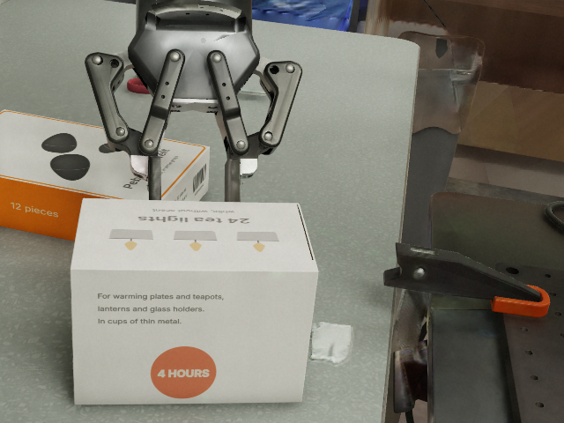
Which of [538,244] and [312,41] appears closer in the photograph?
[538,244]

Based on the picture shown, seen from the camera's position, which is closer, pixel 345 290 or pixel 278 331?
pixel 278 331

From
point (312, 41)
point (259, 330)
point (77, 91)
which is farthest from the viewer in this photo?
point (312, 41)

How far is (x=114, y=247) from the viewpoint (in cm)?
46.2

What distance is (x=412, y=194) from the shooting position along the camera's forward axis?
220.6 cm

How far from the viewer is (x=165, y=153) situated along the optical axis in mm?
700

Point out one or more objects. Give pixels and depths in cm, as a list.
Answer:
- white box [198,321]: 46.3 cm

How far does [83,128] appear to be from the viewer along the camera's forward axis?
73.3 centimetres

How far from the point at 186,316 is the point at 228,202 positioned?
0.302 ft

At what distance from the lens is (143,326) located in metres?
0.460

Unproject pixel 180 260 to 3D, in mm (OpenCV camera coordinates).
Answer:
(-55, 26, 456)

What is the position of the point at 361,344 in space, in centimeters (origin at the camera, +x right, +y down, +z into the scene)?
(5.2, 8.7, 55.7)

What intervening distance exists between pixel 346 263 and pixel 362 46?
619 mm

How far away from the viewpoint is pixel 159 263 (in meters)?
0.451

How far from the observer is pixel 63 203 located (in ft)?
2.070

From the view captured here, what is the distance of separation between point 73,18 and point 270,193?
1.937 ft

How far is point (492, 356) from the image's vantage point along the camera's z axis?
541 millimetres

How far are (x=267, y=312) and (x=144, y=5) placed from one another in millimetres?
209
